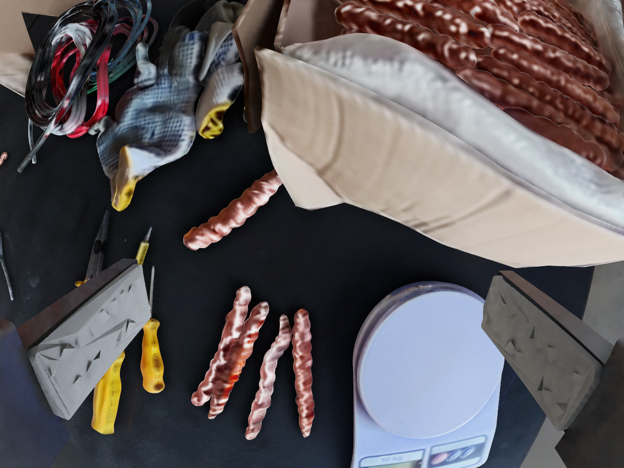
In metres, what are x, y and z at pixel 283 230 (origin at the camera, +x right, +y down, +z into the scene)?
(-0.026, -0.003, 0.291)

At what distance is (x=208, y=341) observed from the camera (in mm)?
281

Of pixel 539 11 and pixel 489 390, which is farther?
pixel 489 390

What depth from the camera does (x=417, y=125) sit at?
109 millimetres

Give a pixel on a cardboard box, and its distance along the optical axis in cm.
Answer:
(490, 180), 11.3 cm

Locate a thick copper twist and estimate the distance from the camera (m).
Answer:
(214, 226), 0.270 m

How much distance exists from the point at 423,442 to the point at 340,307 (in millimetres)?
157

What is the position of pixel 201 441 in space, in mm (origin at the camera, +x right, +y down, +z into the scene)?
(-116, 216, 270)

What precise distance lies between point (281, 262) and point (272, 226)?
0.034 meters

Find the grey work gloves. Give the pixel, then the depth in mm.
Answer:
(156, 113), 290 mm

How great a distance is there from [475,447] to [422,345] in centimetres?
14.7

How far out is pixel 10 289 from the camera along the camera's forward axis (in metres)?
0.283

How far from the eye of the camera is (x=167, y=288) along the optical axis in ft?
0.940

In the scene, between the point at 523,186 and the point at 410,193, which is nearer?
the point at 523,186

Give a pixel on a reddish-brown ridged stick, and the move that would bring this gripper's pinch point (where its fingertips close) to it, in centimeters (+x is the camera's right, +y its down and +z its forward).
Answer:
(586,73), offset (18.9, -12.7, 7.0)

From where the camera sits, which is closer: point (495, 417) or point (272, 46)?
point (272, 46)

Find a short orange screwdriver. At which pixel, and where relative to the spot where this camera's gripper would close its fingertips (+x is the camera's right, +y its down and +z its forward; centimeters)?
[148, 366], offset (-15.7, 11.0, 18.6)

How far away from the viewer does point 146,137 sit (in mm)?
287

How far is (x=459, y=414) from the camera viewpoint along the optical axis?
0.759 feet

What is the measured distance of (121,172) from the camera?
0.269 metres

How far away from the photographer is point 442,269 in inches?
11.23

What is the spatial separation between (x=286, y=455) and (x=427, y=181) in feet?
0.949
